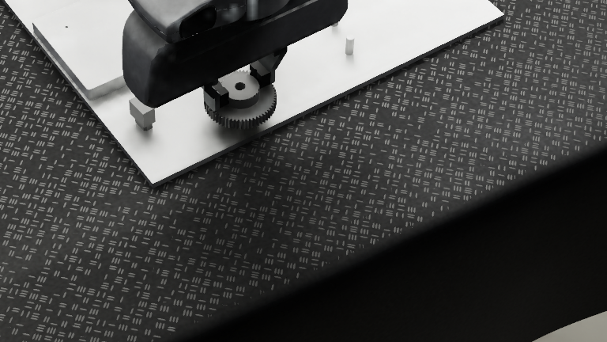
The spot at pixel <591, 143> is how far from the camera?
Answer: 1188 mm
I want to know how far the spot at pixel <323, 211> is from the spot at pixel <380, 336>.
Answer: 135 mm
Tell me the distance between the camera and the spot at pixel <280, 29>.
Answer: 1111 mm
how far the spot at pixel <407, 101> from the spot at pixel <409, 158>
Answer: 68 mm
